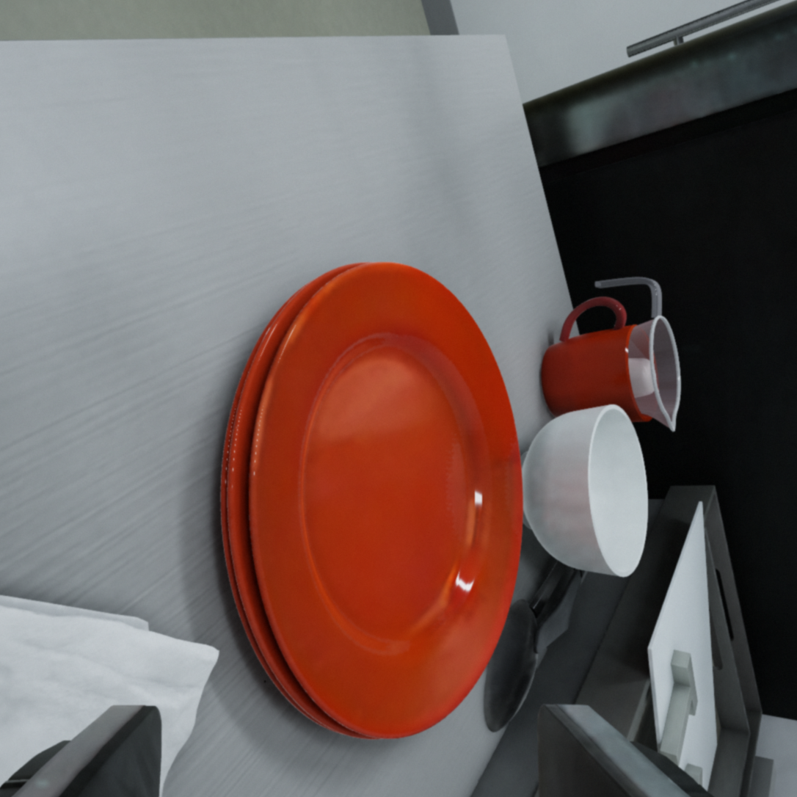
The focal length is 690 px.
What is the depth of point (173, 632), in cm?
29.1
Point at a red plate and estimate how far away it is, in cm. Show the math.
Location: (354, 552)
Edge pixels: (386, 261), (386, 738)
Size in the image = 738 − 261 = 477 px
Physical size ≈ 24.8 cm
Distance = focal length × physical size ÷ size in the image = 690 × 24.8 ÷ 477 = 35.9 cm
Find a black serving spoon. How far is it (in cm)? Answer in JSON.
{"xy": [503, 666], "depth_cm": 48.7}
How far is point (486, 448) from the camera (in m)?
0.461
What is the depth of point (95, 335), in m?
0.277
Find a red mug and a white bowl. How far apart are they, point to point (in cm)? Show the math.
Red mug: at (602, 374), depth ≈ 55.9 cm
White bowl: at (594, 463), depth ≈ 58.7 cm
Offset across the image ≈ 7.5 cm
Depth offset = 58.7 − 55.9 = 2.8 cm
Distance = √(offset across the image² + depth offset²) = √(7.5² + 2.8²) = 8.0 cm
